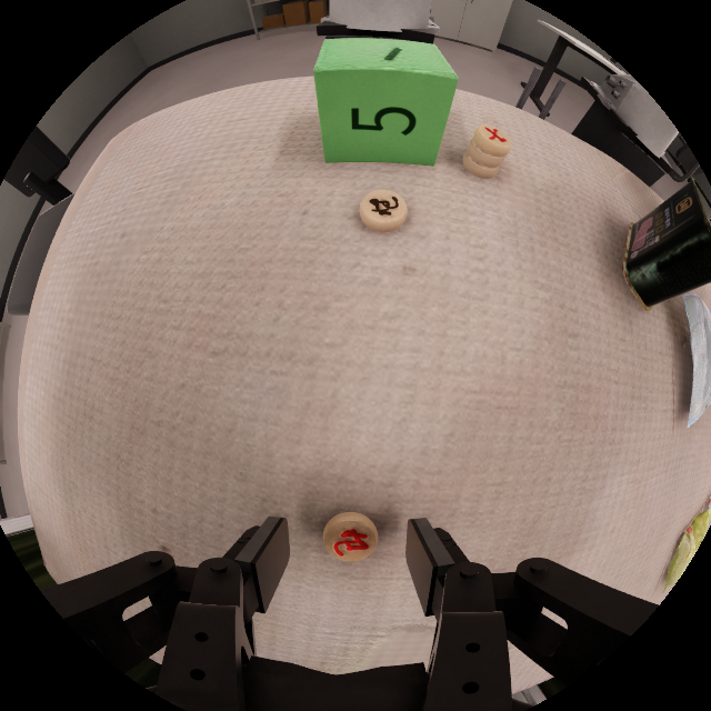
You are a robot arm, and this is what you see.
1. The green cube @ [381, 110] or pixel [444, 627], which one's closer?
pixel [444, 627]
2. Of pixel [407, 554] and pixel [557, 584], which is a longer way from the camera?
pixel [407, 554]
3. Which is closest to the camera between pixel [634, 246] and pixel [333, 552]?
pixel [333, 552]
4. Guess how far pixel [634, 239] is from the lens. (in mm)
123 millimeters
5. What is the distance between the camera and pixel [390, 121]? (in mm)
107 millimeters
